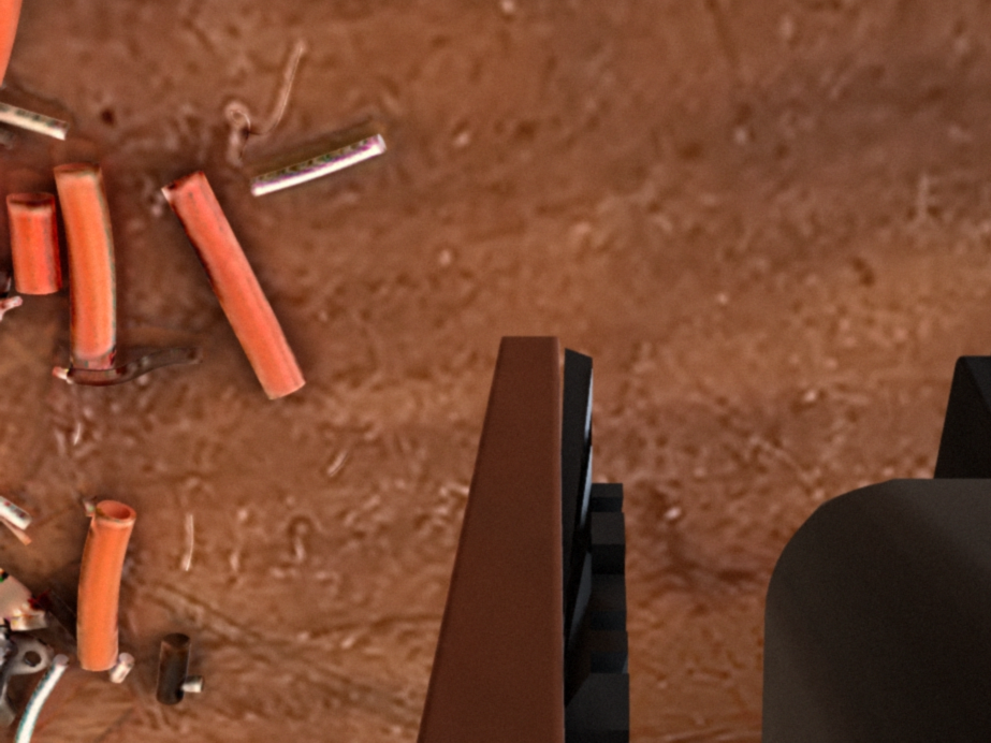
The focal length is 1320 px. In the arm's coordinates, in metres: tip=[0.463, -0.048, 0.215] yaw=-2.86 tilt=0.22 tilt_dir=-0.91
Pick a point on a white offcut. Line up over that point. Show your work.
White offcut: pixel (286, 175)
Going straight down, the gripper lands at: (712, 135)
Error right in the image ≈ -0.074 m
Error up in the image ≈ -0.008 m
Image right, in the arm's axes = (cos(yaw), sin(yaw)) = (cos(-2.86), sin(-2.86)) = (-0.961, -0.278)
Image up, in the arm's axes = (-sin(yaw), cos(yaw)) = (0.278, -0.961)
Move = error right × image right + error up × image up = -0.074 × (-0.961, -0.278) + (-0.008) × (0.278, -0.961) = (0.069, 0.028) m
New position = tip + move = (0.463, -0.048) + (0.069, 0.028) = (0.532, -0.020) m
Length of the move = √(0.069² + 0.028²) = 0.074 m
Already lined up (within 0.02 m)? 0.074 ≥ 0.02, so no
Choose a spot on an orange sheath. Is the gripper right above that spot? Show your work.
Orange sheath: pixel (97, 600)
Going straight down, the gripper lands at: (712, 135)
Error right in the image ≈ -0.117 m
Error up in the image ≈ -0.093 m
Image right, in the arm's axes = (cos(yaw), sin(yaw)) = (cos(-2.86), sin(-2.86)) = (-0.961, -0.278)
Image up, in the arm's axes = (-sin(yaw), cos(yaw)) = (0.278, -0.961)
Move = error right × image right + error up × image up = -0.117 × (-0.961, -0.278) + (-0.093) × (0.278, -0.961) = (0.087, 0.122) m
New position = tip + move = (0.463, -0.048) + (0.087, 0.122) = (0.550, 0.074) m
Length of the move = √(0.087² + 0.122²) = 0.150 m
Lined up (within 0.02 m)? 0.150 ≥ 0.02, so no
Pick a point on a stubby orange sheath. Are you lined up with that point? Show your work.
Stubby orange sheath: pixel (39, 241)
Going straight down, the gripper lands at: (712, 135)
Error right in the image ≈ -0.120 m
Error up in the image ≈ -0.019 m
Image right, in the arm's axes = (cos(yaw), sin(yaw)) = (cos(-2.86), sin(-2.86)) = (-0.961, -0.278)
Image up, in the arm's axes = (-sin(yaw), cos(yaw)) = (0.278, -0.961)
Move = error right × image right + error up × image up = -0.120 × (-0.961, -0.278) + (-0.019) × (0.278, -0.961) = (0.110, 0.052) m
New position = tip + move = (0.463, -0.048) + (0.110, 0.052) = (0.573, 0.004) m
Length of the move = √(0.110² + 0.052²) = 0.122 m
Lined up (within 0.02 m)? 0.122 ≥ 0.02, so no
